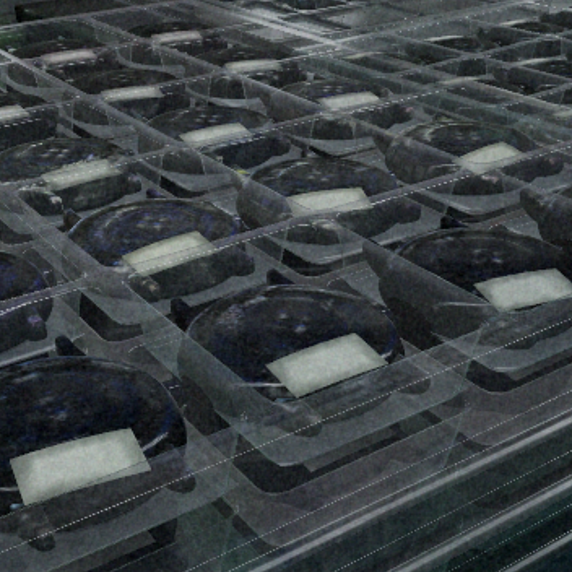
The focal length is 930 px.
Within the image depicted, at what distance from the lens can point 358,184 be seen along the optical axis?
252 millimetres

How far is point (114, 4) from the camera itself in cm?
69.3

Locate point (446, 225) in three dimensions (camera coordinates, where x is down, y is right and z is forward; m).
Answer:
(-0.015, 0.040, 0.236)

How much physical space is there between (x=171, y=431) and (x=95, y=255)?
2.82 inches

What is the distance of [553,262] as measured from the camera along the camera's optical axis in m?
0.211

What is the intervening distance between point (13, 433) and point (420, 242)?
10.8 centimetres

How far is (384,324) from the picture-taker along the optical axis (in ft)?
0.617

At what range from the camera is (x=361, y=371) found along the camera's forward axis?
0.172 metres

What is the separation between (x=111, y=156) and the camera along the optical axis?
275 mm

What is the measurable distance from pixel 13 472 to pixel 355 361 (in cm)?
6.5

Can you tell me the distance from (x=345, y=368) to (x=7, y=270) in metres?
0.085

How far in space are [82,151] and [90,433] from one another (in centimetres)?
14.1

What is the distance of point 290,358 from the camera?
0.570 feet

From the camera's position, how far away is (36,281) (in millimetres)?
206

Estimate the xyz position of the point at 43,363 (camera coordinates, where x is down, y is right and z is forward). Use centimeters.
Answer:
(1.5, -4.6, 17.5)

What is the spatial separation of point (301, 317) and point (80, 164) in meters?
0.109

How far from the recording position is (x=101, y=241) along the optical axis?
8.76 inches

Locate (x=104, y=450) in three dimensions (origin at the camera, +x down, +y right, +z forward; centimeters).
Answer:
(2.7, -3.0, 14.9)
